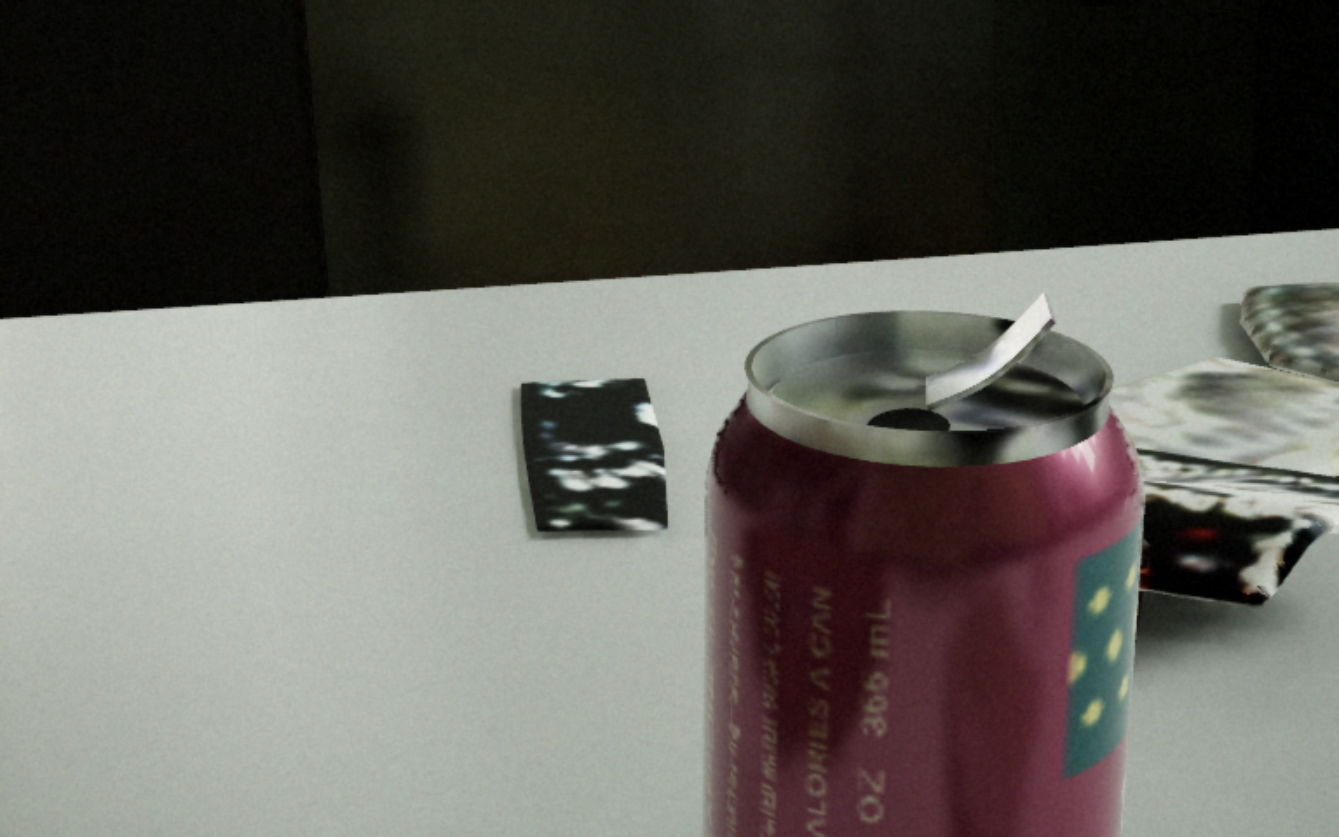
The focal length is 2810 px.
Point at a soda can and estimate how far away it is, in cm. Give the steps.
Pixel: (958, 574)
Edges: (704, 563), (1140, 567)
Size in the image = sqrt((1140 - 704)**2 + (567 - 563)**2) = 436 px
Physical size ~ 6.4 cm
Distance = focal length * physical size / size in the image = 2810 * 6.4 / 436 = 41.2 cm
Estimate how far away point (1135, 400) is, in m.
0.731
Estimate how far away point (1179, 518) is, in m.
0.600
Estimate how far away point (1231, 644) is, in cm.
61.2
